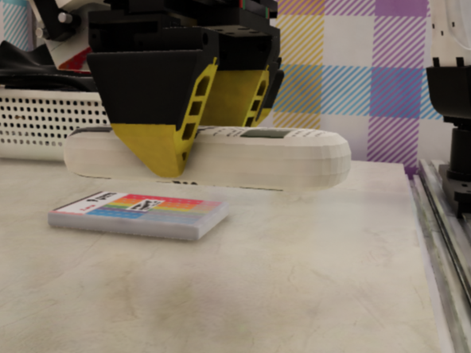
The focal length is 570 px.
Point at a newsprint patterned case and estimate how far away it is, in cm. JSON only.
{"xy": [220, 161], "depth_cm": 28.5}
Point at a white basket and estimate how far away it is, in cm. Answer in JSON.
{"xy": [51, 151], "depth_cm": 83.5}
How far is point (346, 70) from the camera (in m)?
1.01
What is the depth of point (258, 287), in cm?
37.3
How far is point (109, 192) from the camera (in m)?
0.58
